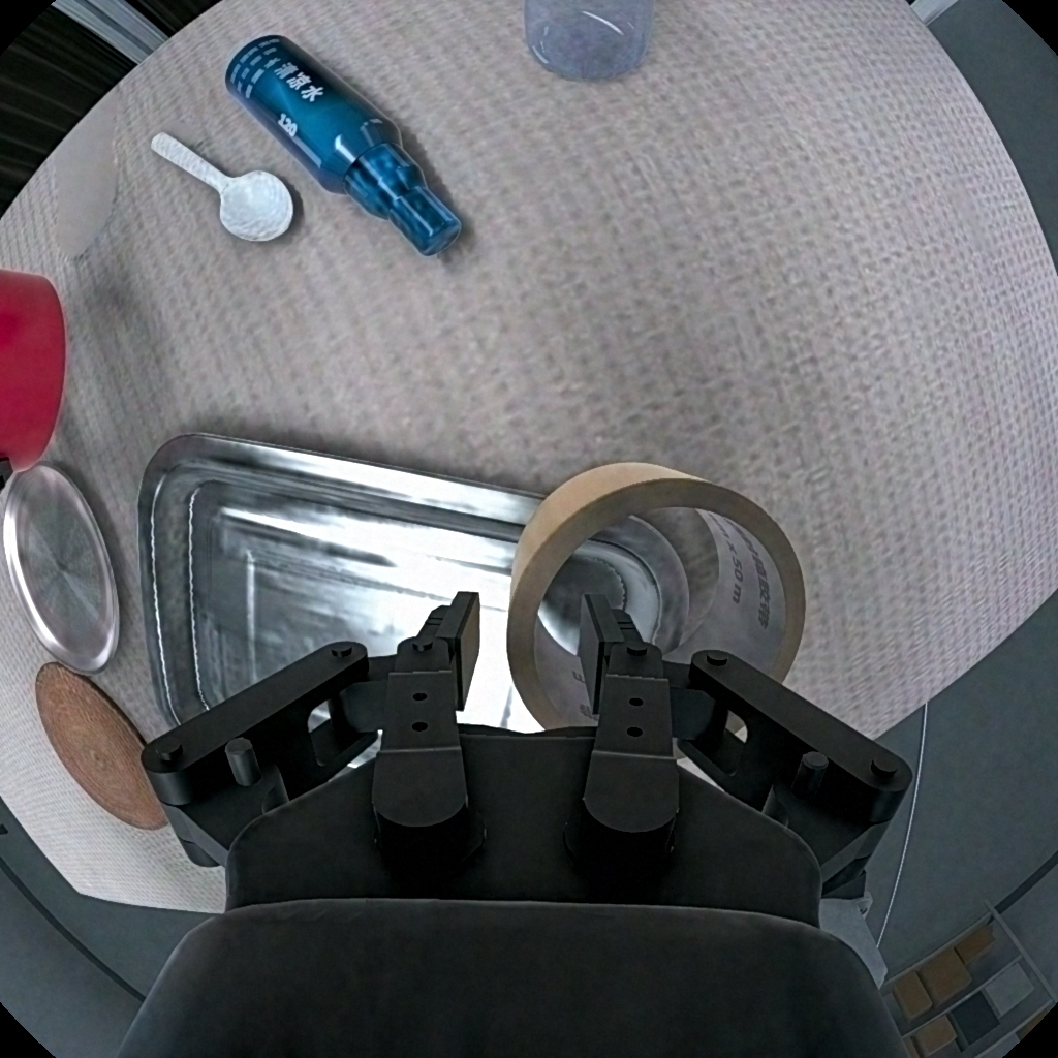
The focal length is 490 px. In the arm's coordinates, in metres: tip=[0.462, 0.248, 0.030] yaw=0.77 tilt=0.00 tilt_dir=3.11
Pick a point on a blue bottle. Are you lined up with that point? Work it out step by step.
Blue bottle: pixel (332, 142)
Where the gripper would land: (531, 586)
Error right in the picture ~ -0.076 m
Error up in the picture ~ 0.173 m
Picture right, in the arm's axes = (cos(yaw), sin(yaw)) = (cos(0.77), sin(0.77)) = (0.718, 0.696)
Picture up, in the arm's axes = (-sin(yaw), cos(yaw)) = (-0.696, 0.718)
Move = error right * picture right + error up * picture up = -0.076 * (0.718, 0.696) + 0.173 * (-0.696, 0.718) = (-0.175, 0.071) m
Goal = tip + move = (0.462, 0.248) + (-0.175, 0.071) = (0.287, 0.319) m
Length of the move = sqrt((-0.175)**2 + 0.071**2) = 0.189 m
Lined up (within 0.02 m)? 0.189 >= 0.02, so no
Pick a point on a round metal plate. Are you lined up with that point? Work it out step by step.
Round metal plate: pixel (49, 570)
Where the gripper would land: (531, 586)
Error right in the picture ~ -0.320 m
Error up in the picture ~ -0.017 m (measured parallel to the ground, though from here the point appears above the landing spot)
Picture right, in the arm's axes = (cos(yaw), sin(yaw)) = (cos(0.77), sin(0.77)) = (0.718, 0.696)
Picture up, in the arm's axes = (-sin(yaw), cos(yaw)) = (-0.696, 0.718)
Move = error right * picture right + error up * picture up = -0.320 * (0.718, 0.696) + (-0.017) * (-0.696, 0.718) = (-0.218, -0.235) m
Goal = tip + move = (0.462, 0.248) + (-0.218, -0.235) = (0.244, 0.013) m
Length of the move = sqrt((-0.218)**2 + (-0.235)**2) = 0.321 m
Lined up (within 0.02 m)? 0.321 >= 0.02, so no
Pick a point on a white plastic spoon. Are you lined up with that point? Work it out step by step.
White plastic spoon: pixel (262, 210)
Where the gripper would land: (531, 586)
Error right in the picture ~ -0.127 m
Error up in the picture ~ 0.168 m
Picture right, in the arm's axes = (cos(yaw), sin(yaw)) = (cos(0.77), sin(0.77)) = (0.718, 0.696)
Picture up, in the arm's axes = (-sin(yaw), cos(yaw)) = (-0.696, 0.718)
Move = error right * picture right + error up * picture up = -0.127 * (0.718, 0.696) + 0.168 * (-0.696, 0.718) = (-0.208, 0.032) m
Goal = tip + move = (0.462, 0.248) + (-0.208, 0.032) = (0.254, 0.280) m
Length of the move = sqrt((-0.208)**2 + 0.032**2) = 0.210 m
Lined up (within 0.02 m)? 0.210 >= 0.02, so no
